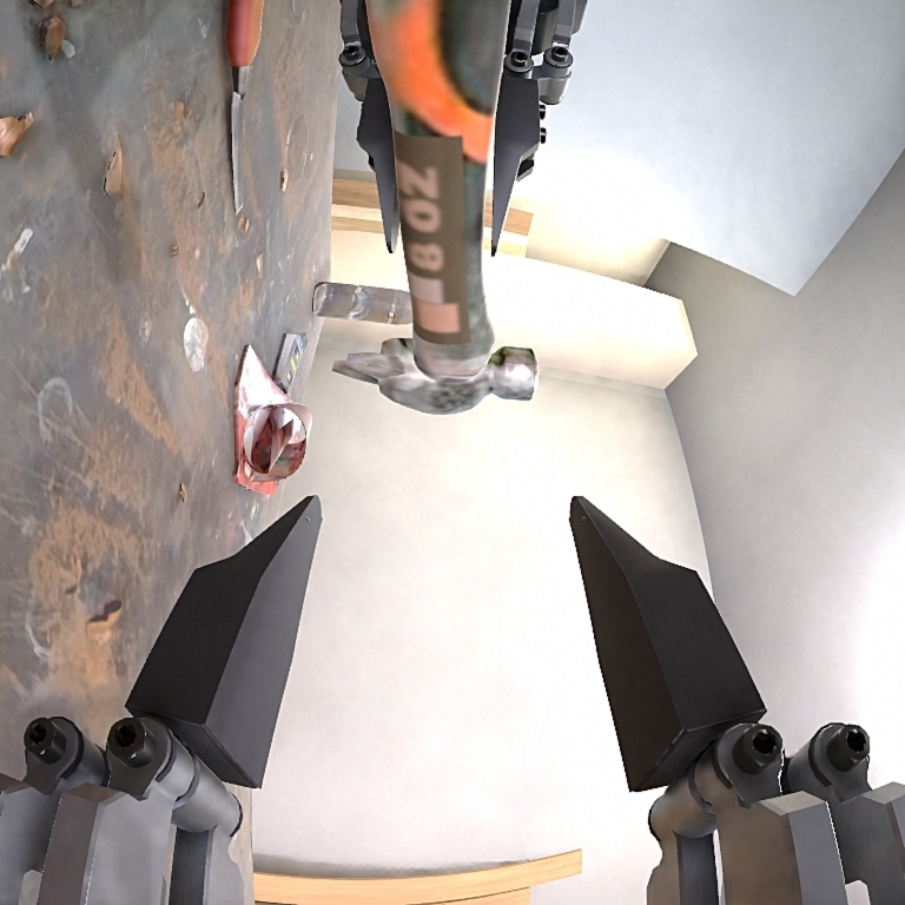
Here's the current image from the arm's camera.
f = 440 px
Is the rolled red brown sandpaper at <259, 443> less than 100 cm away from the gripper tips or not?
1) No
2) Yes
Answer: 2)
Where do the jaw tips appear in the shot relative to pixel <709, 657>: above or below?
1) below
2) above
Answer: 2)
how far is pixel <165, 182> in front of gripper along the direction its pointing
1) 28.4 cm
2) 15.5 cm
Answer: 2)
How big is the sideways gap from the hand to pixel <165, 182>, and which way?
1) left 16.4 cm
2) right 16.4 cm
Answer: 1)
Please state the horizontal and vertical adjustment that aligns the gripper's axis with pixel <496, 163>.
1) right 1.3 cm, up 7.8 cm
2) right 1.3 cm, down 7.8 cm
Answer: 1)
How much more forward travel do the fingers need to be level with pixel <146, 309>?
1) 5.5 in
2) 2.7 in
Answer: 1)
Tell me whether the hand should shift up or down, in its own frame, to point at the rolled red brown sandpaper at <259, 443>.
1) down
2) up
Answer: 1)
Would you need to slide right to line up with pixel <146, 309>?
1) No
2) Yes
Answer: 1)
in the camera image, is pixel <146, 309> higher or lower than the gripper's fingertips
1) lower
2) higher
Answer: 2)
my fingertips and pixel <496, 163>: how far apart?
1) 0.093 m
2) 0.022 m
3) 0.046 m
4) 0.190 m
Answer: 1)
